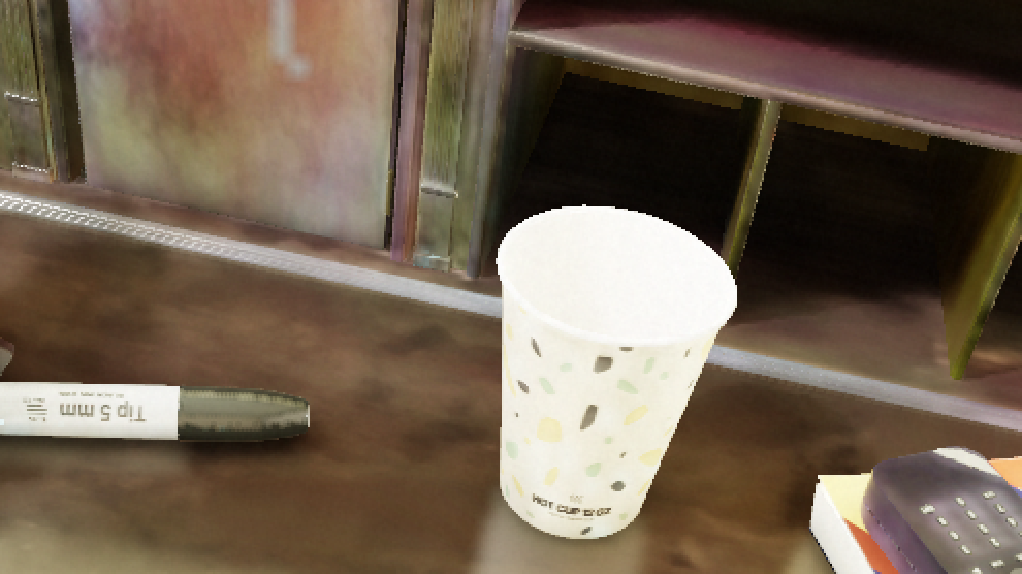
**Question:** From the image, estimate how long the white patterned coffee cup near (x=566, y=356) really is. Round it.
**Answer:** I'd say 13 centimeters.

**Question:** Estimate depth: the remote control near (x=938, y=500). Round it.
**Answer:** Roughly 50 centimeters from the viewpoint.

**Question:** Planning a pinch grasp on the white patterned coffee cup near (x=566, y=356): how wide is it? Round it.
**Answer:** About 7 centimeters.

